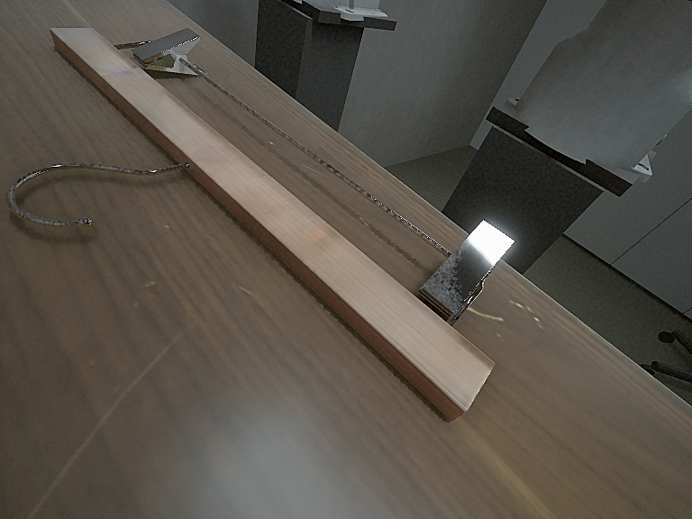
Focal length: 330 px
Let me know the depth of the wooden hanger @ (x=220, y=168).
6.8 in
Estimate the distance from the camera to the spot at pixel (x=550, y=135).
14.2 in
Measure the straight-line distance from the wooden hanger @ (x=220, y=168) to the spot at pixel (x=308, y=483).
5.8 in
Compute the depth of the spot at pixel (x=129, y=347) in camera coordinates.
4.4 in
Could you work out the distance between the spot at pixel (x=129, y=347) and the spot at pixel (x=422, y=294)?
4.7 in
